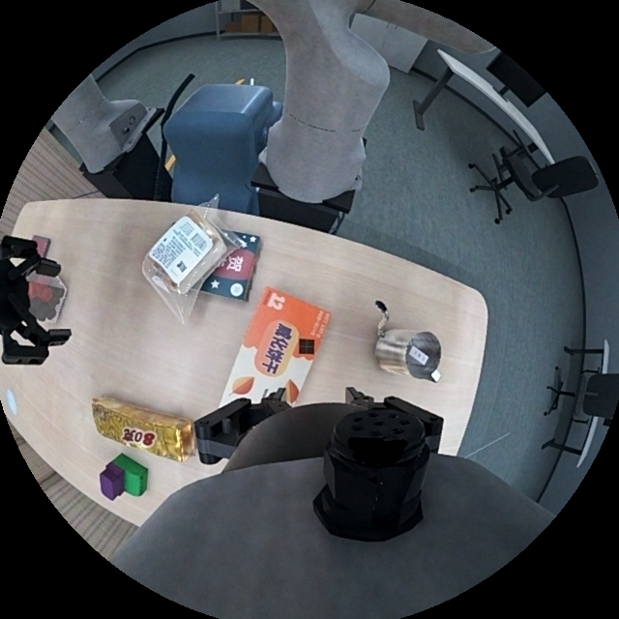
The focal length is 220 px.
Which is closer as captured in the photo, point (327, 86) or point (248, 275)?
point (327, 86)

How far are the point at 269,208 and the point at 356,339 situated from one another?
27.3 cm

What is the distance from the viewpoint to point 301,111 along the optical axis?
6.78 inches

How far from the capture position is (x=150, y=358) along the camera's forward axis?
0.273 m

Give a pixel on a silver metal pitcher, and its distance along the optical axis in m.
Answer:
(387, 352), 0.290 m

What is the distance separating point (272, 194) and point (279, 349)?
24.8cm

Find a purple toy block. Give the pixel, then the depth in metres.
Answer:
(114, 468), 0.193 metres

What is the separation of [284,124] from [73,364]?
535mm

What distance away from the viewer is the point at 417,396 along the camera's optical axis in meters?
0.333

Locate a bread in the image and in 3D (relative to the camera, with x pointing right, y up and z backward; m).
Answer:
(204, 232), at (-0.128, 0.094, -0.240)

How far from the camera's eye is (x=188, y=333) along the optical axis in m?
0.287

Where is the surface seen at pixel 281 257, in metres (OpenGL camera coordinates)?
(-0.040, 0.076, -0.319)

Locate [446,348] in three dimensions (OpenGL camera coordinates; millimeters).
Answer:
(252, -72, -351)

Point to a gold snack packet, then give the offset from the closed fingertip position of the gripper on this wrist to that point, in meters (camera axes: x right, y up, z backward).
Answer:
[157,441], offset (-0.219, -0.103, -0.029)

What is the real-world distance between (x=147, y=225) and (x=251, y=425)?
14.01 inches

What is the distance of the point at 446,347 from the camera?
1.152 feet

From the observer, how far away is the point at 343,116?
0.168 meters

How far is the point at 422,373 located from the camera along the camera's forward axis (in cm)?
27.2

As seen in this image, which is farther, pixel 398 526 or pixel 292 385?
pixel 292 385

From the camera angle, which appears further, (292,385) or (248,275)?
(248,275)

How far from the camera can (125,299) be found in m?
0.272
